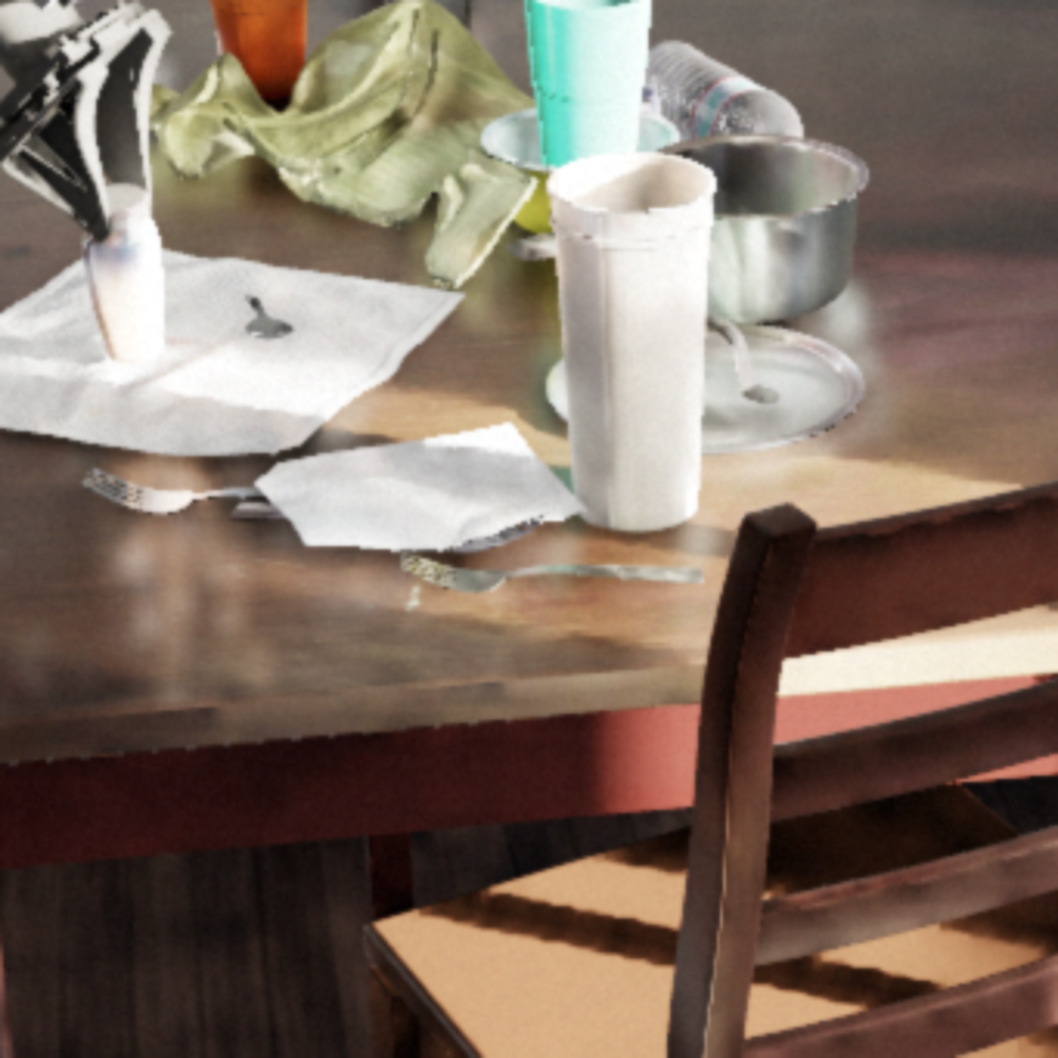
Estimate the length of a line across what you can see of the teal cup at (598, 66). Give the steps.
Physical size: about 7.8 cm
Edge pixels: (530, 66), (645, 66)
Size in pixels = 645 - 530 = 115 px
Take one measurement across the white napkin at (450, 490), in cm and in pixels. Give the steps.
Physical size: about 16.1 cm
Edge pixels: (286, 517), (551, 474)
Size in pixels = sqrt((551 - 286)^2 + (517 - 474)^2) = 268 px
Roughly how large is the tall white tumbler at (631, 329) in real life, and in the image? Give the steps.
Physical size: about 21.1 cm
Edge pixels: (631, 152), (631, 529)
Size in pixels = 529 - 152 = 377 px
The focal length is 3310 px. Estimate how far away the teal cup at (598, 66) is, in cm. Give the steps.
Distance from the camera = focal length * physical size / size in pixels = 3310 * 7.8 / 115 = 224.5 cm
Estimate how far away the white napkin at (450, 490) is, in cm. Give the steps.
Distance from the camera = focal length * physical size / size in pixels = 3310 * 16.1 / 268 = 198.8 cm
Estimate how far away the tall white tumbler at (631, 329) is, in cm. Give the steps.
Distance from the camera = focal length * physical size / size in pixels = 3310 * 21.1 / 377 = 185.3 cm
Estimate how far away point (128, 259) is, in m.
2.020
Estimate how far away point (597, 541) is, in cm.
185.1
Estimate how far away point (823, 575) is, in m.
1.472
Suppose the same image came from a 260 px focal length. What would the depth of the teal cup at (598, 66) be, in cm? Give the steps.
Distance from the camera = focal length * physical size / size in pixels = 260 * 7.8 / 115 = 17.6 cm
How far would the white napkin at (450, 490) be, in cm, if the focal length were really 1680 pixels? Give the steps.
Distance from the camera = focal length * physical size / size in pixels = 1680 * 16.1 / 268 = 100.9 cm
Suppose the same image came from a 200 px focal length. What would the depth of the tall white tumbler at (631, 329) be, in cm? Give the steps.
Distance from the camera = focal length * physical size / size in pixels = 200 * 21.1 / 377 = 11.2 cm
